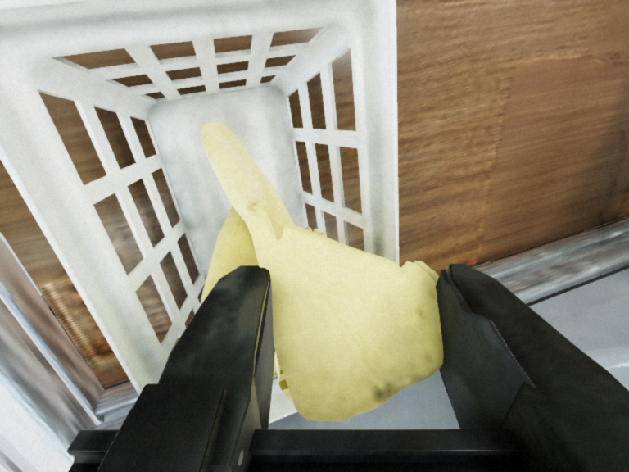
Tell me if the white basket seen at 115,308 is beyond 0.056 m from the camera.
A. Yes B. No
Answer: A
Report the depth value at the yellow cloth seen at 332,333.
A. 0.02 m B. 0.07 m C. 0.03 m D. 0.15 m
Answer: B
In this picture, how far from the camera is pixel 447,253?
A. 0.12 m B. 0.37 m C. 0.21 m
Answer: C
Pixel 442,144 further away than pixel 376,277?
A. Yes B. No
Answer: A
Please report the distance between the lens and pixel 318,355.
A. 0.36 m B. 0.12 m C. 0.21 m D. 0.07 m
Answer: D
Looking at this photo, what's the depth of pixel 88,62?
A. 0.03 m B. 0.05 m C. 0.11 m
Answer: C
